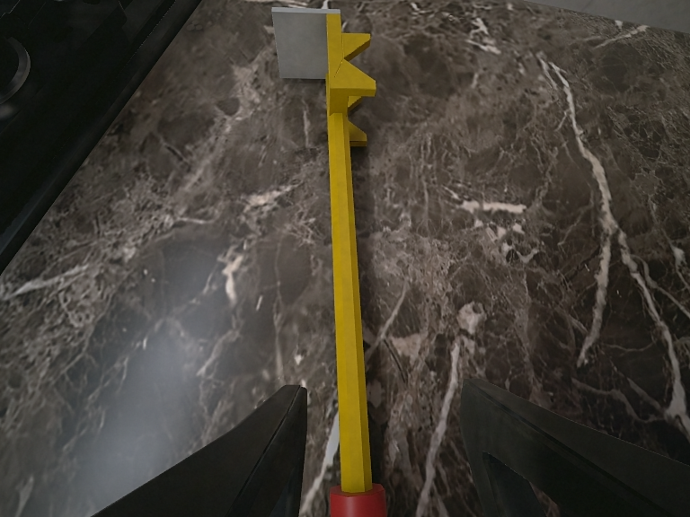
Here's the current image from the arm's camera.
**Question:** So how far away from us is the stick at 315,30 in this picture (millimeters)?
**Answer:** Looks like 206 millimeters.

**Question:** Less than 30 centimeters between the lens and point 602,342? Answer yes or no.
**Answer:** yes

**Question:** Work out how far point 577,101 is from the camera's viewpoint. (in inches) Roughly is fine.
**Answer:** 10 inches, roughly.

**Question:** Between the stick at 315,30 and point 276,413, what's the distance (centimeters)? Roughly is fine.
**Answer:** About 22 centimeters.

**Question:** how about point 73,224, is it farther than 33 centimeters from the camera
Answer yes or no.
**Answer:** no

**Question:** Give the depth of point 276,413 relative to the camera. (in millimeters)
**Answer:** 65 millimeters.

